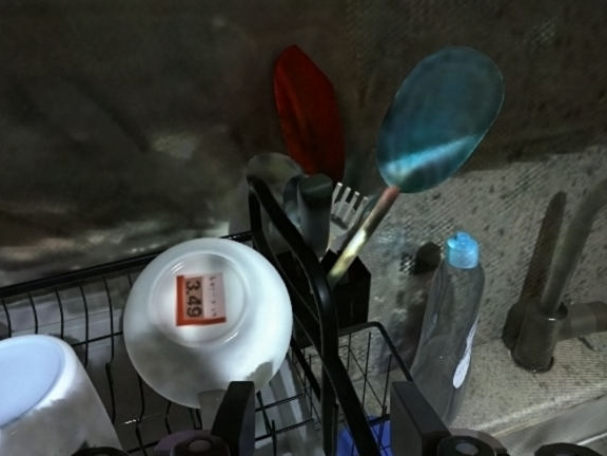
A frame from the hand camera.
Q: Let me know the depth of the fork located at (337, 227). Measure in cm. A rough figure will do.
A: 36 cm.
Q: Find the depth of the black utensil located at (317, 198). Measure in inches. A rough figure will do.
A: 9 in.
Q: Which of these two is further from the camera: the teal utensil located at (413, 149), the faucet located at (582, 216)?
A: The faucet.
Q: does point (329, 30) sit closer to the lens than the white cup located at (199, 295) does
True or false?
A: False.
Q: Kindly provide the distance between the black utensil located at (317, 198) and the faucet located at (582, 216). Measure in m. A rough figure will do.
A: 0.45 m.
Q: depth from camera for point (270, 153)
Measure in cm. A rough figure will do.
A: 36 cm.
